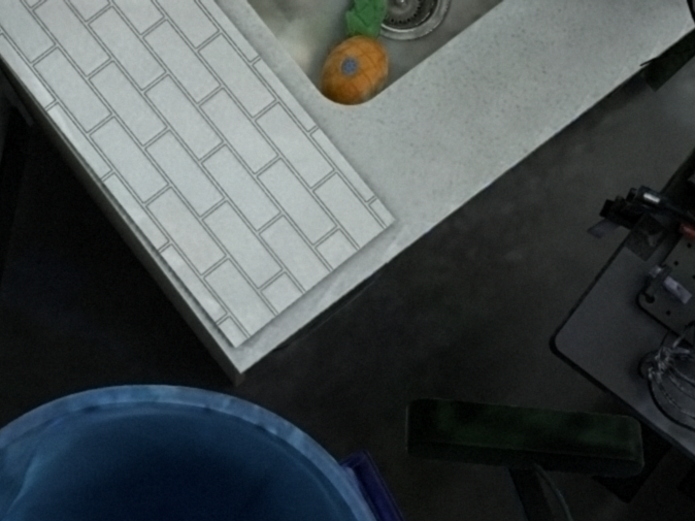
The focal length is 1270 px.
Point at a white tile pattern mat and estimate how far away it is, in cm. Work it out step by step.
Location: (170, 89)
Edges: (96, 174), (253, 48)
Apparent size = √((253 − 96)² + (174 − 48)²) = 201 px
Real size ≈ 21.8 cm
Depth = focal length × real size / apparent size = 1270 × 21.8 / 201 = 137.7 cm
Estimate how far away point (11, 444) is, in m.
1.361
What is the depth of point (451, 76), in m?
1.374
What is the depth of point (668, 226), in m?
1.441
